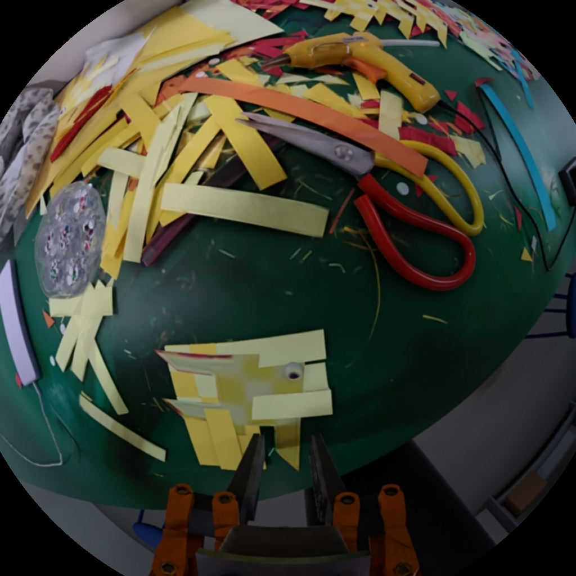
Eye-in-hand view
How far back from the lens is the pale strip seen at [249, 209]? 0.130 metres
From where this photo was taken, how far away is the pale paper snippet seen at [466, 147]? 0.134 metres
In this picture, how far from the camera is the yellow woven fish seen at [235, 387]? 0.137 metres
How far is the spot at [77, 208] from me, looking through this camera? 0.130 metres
